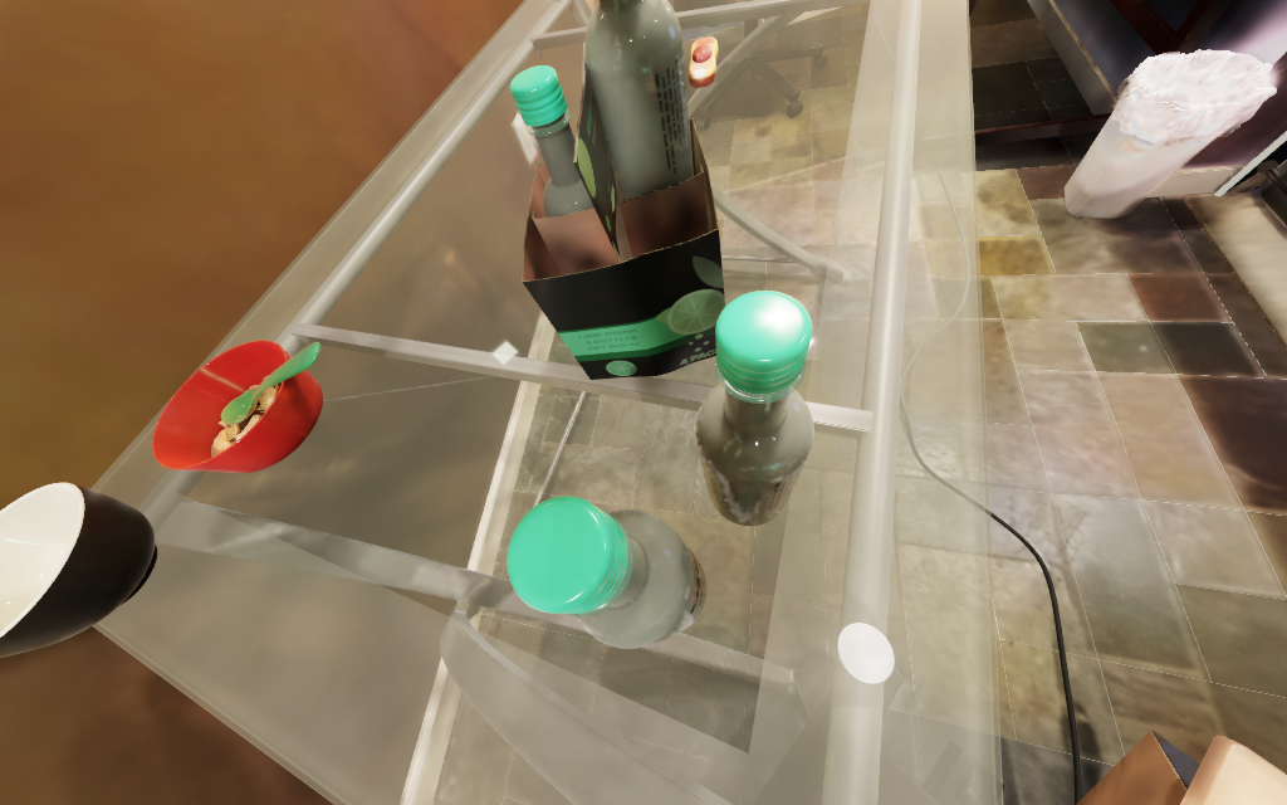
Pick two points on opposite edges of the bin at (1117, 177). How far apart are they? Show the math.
Actual size ≈ 25.0 cm
Opposite edges: (1125, 79), (1187, 161)
Size in pixels = √((1187 - 1125)² + (161 - 79)²) = 103 px
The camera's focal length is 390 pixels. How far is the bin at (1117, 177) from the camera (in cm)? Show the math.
Distance from the camera = focal length · actual size / size in pixels = 390 · 25.0 / 103 = 94.7 cm
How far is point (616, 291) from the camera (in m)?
0.220
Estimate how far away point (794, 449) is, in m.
0.146
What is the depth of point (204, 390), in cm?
35.0
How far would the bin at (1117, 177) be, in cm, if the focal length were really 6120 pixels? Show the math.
Distance from the camera = focal length · actual size / size in pixels = 6120 · 25.0 / 103 = 1485.4 cm
